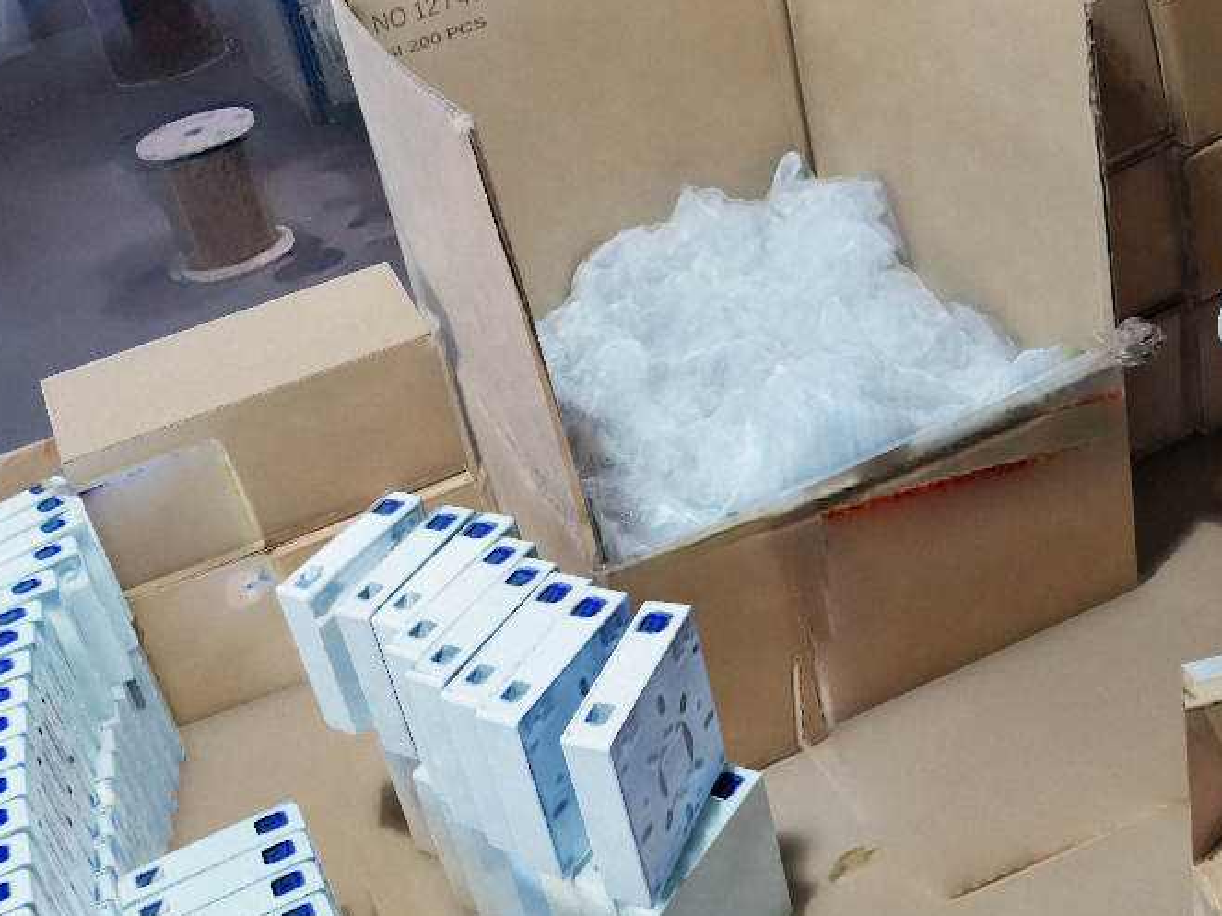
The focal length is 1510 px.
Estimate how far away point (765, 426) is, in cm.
73.1
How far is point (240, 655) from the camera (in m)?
0.904
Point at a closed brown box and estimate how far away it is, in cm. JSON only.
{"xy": [192, 472], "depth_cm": 85.6}
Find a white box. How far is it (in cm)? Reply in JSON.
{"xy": [657, 773], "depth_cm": 59.2}
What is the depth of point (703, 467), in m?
0.758
